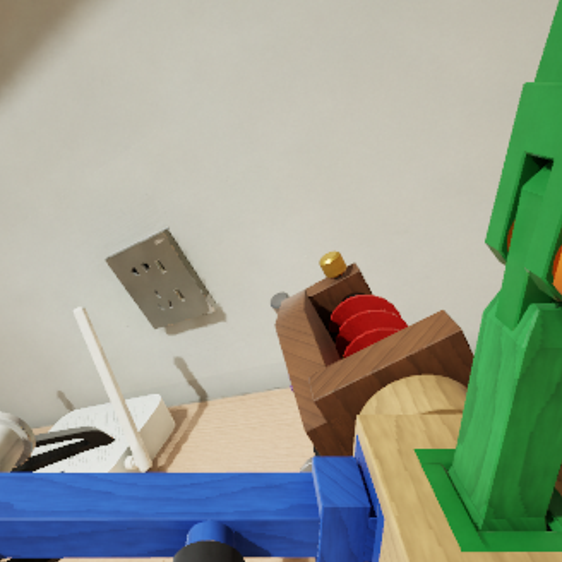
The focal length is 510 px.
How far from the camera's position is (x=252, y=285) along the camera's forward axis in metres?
0.443

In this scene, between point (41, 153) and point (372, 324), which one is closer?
point (372, 324)

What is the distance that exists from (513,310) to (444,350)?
49mm

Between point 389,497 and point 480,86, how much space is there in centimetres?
27.9

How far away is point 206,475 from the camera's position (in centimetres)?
9.9

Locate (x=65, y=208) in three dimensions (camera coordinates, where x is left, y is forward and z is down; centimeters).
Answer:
(20.5, 47.7, -6.7)

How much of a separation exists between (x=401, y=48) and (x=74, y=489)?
296mm

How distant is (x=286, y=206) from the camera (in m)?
0.390

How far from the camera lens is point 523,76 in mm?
295

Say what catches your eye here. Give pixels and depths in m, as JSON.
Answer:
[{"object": "light wooden block", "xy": [427, 554], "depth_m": 0.073}]

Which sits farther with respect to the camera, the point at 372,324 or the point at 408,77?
the point at 408,77

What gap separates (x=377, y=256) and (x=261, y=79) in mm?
146

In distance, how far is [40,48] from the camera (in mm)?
396

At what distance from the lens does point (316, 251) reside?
1.315 ft

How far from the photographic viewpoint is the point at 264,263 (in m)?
0.425

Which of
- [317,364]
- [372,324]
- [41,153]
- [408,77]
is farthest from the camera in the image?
[41,153]

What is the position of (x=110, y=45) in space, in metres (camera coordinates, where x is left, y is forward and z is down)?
(0.123, 0.374, -0.166)

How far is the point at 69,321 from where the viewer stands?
57.4 cm
